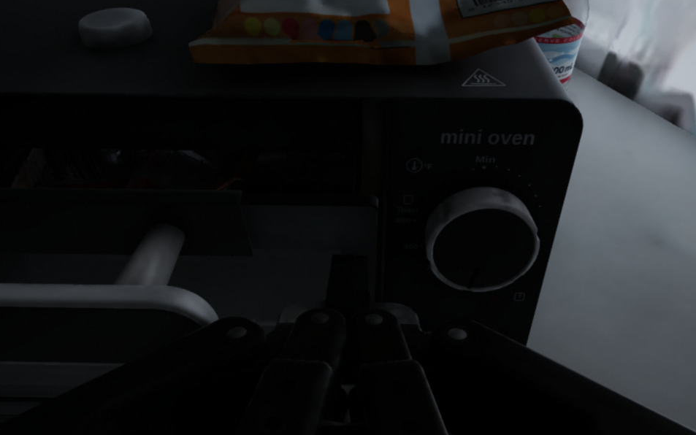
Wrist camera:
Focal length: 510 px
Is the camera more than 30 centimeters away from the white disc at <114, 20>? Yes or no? no
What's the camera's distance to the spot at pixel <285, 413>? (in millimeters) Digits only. 81
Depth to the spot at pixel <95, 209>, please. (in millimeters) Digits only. 146
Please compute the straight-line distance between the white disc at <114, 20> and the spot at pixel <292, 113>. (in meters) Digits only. 0.09
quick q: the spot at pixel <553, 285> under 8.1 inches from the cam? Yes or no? no
